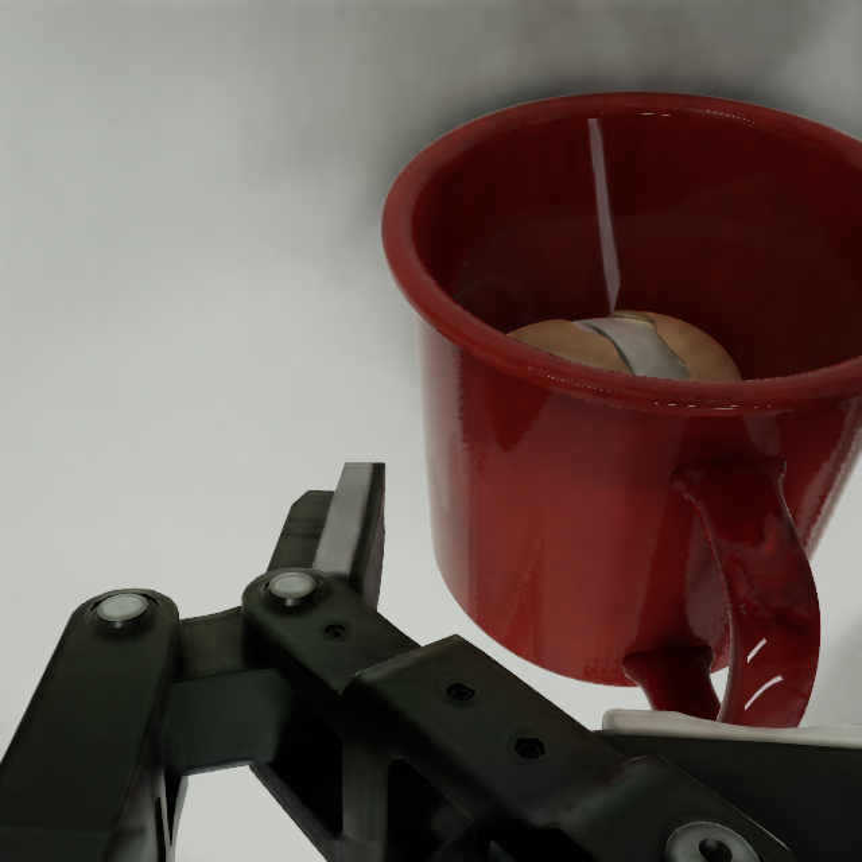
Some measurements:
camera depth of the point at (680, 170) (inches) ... 7.4
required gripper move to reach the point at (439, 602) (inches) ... left 1.5; down 3.2; forward 3.6
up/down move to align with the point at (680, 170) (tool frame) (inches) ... up 2.1
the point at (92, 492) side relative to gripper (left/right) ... left
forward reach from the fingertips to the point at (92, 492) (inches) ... 3.1
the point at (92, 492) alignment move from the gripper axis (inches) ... left 5.3; down 1.6
